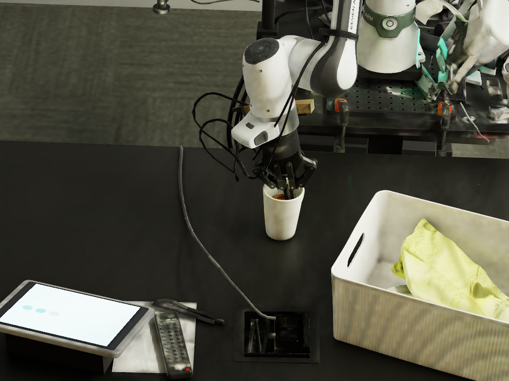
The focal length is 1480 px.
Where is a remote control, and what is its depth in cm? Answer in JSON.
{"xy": [165, 322], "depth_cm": 274.7}
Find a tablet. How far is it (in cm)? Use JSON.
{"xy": [33, 315], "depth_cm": 267.8}
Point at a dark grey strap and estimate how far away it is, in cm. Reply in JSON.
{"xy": [217, 320], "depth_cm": 277.5}
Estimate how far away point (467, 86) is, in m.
3.429
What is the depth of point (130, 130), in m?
4.632
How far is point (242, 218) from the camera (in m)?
3.053
